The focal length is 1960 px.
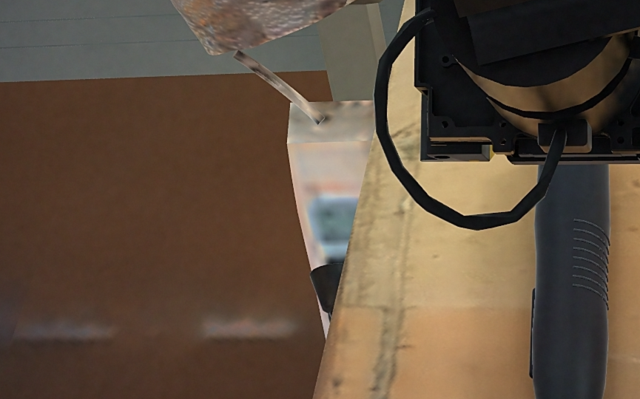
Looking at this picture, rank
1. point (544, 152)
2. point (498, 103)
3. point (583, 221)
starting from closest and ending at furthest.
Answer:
point (498, 103) → point (544, 152) → point (583, 221)

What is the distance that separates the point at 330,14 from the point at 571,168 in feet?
0.707

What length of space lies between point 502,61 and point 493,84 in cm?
1.0

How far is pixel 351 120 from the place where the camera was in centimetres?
110.2

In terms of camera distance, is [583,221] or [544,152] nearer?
[544,152]

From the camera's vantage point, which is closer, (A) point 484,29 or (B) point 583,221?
(A) point 484,29

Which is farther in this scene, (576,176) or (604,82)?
(576,176)

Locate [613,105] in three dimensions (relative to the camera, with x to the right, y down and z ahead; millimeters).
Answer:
(96, -31, 637)

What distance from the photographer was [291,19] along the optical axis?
3.439 ft

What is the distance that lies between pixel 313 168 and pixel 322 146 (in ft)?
0.061

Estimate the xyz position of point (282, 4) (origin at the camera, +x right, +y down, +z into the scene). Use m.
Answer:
(-0.020, -0.104, 1.040)

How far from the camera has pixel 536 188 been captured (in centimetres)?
60.8

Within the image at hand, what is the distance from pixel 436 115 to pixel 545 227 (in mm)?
195

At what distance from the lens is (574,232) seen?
2.791ft

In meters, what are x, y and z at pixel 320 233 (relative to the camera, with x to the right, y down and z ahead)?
(0.000, 0.020, 1.147)

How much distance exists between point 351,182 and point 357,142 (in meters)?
0.032

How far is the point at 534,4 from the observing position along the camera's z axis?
1.842 feet

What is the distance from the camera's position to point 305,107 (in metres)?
1.100

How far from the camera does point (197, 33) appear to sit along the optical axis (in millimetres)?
1086

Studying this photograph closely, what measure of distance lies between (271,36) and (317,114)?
0.203 feet

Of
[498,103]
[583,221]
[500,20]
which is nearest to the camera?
[500,20]

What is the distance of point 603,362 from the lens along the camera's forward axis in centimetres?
81.2

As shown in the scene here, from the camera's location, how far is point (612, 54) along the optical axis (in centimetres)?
57.7
